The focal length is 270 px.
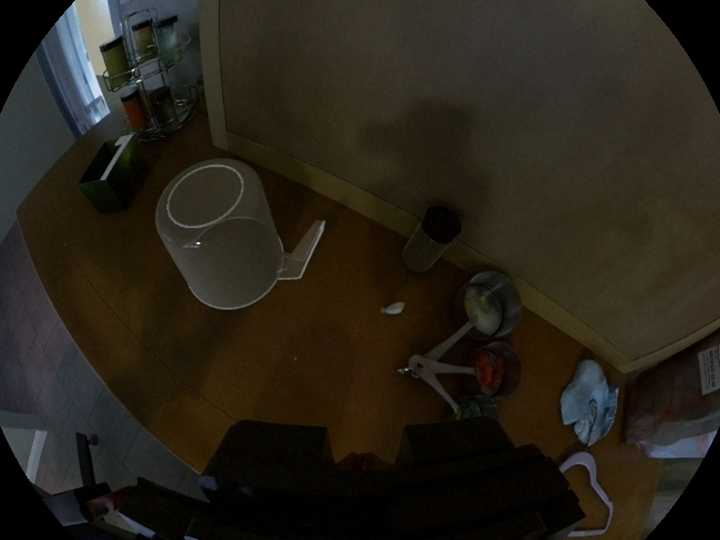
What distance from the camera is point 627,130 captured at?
4.98 inches

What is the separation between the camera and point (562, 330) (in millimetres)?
346

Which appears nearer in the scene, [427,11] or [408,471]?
[408,471]

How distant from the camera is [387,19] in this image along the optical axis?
0.161 m

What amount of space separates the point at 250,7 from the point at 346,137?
0.663ft

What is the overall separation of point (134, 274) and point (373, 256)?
32.7 centimetres

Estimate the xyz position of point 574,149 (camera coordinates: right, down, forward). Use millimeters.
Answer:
(193, -109, 172)

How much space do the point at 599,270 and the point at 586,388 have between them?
0.642 feet

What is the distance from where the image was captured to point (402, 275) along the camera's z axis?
340 millimetres

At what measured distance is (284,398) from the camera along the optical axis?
0.828ft

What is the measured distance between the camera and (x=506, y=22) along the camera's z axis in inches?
4.86

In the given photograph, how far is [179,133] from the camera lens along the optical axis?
0.396 m

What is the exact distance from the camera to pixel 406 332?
0.308 metres

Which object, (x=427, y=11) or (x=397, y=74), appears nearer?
(x=427, y=11)

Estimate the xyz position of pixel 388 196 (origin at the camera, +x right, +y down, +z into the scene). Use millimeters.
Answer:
(36, -92, 327)

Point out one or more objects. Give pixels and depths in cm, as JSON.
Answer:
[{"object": "light blue cloth", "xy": [581, 385], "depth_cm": 29.3}, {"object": "wire spice rack", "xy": [154, 125], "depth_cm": 39.2}, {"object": "open box", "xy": [114, 162], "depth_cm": 25.4}, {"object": "metal measuring cups", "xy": [498, 290], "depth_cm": 33.4}]

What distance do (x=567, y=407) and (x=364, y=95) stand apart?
49.0cm

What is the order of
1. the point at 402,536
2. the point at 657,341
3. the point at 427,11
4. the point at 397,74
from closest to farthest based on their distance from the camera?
the point at 402,536 → the point at 427,11 → the point at 397,74 → the point at 657,341
